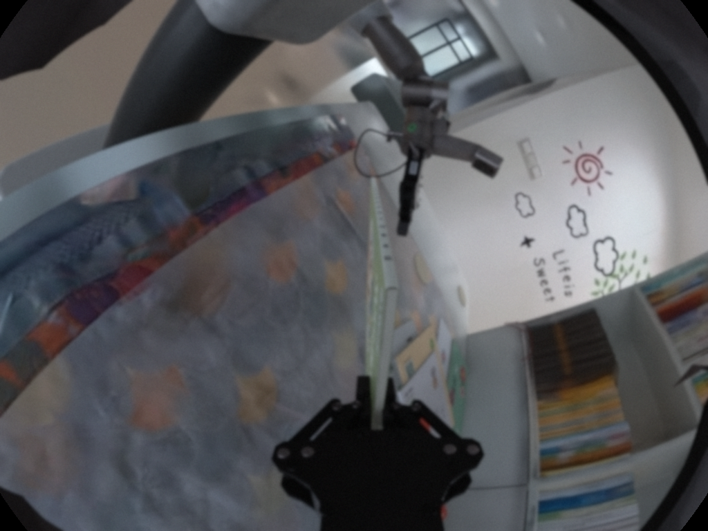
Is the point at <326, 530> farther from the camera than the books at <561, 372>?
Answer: No.
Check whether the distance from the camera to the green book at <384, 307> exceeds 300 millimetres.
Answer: No.
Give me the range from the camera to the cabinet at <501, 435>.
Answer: Approximately 510 millimetres.
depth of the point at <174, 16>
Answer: Approximately 173 millimetres.
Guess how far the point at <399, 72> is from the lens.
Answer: Approximately 428 millimetres.
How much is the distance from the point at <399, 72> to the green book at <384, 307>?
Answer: Approximately 482 millimetres.
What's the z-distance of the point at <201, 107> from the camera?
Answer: Approximately 289 millimetres.
